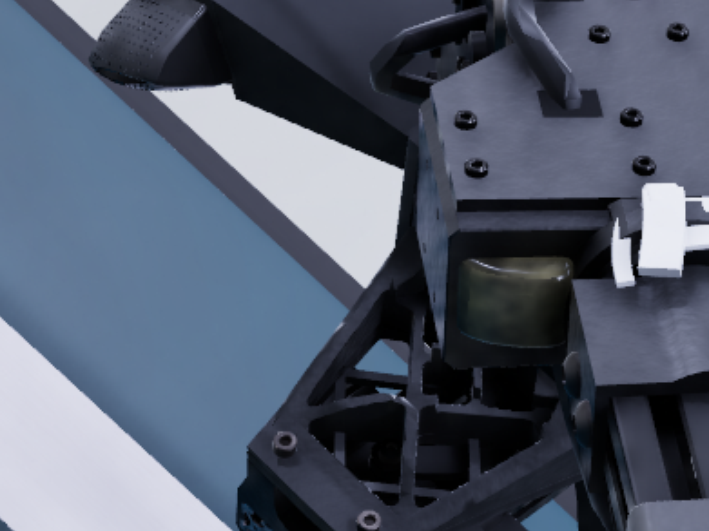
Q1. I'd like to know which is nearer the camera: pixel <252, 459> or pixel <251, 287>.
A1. Pixel <252, 459>.

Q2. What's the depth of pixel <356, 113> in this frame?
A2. 1.17 m.

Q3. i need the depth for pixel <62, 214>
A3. 1.50 m.

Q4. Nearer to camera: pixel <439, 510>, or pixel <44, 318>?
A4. Pixel <439, 510>.

